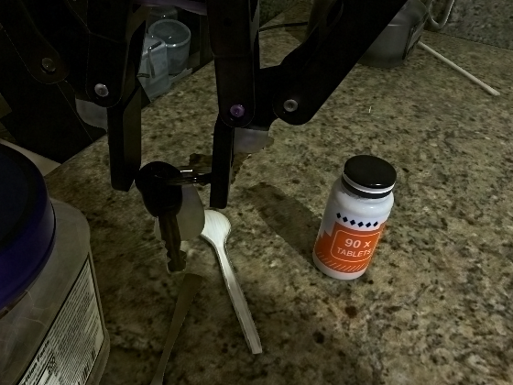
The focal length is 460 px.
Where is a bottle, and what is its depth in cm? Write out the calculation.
Location: (359, 232)
Edges: (320, 222), (378, 239)
Size in the image = √((378 - 320)² + (239 - 222)²) = 60 px
Real size ≈ 4.9 cm
Depth = focal length · real size / size in the image = 460 · 4.9 / 60 = 37.6 cm
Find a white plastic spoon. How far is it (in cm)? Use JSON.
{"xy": [220, 226], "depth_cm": 43.6}
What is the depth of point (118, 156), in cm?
17.5
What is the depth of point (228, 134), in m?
0.16
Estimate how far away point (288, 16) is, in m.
0.90
